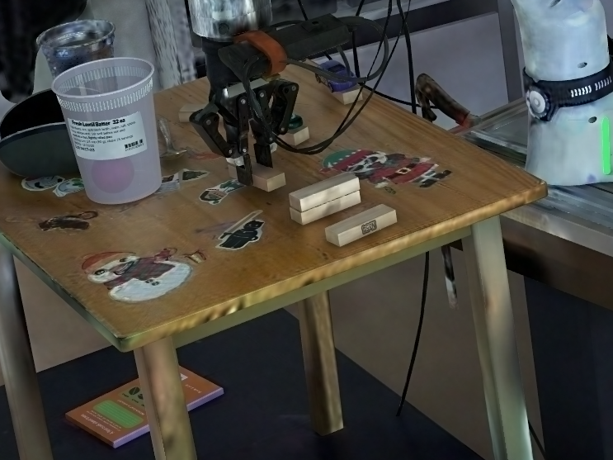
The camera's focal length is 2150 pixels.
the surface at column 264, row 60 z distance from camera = 2.25 meters.
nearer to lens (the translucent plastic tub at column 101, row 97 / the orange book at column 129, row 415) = The translucent plastic tub.
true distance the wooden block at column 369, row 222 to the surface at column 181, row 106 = 0.51 meters.
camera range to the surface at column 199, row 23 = 2.30 meters.
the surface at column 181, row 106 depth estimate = 2.68 meters.
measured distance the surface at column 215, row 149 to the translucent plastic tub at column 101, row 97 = 0.14 meters.
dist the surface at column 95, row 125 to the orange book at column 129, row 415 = 0.79 meters.
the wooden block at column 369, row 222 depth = 2.25 meters.
